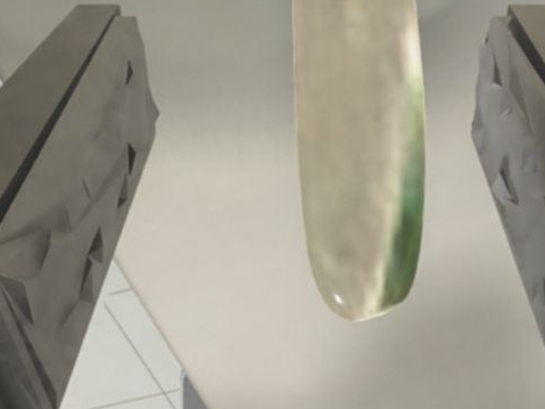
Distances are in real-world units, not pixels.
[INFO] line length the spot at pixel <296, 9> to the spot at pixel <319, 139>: 0.019 metres
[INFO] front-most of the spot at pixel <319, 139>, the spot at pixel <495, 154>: The spot at pixel <495, 154>
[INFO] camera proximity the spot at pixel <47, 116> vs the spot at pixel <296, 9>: The spot at pixel <47, 116>
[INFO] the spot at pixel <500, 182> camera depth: 0.060 metres
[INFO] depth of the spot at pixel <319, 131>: 0.091 metres
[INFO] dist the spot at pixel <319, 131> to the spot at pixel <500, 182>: 0.035 metres
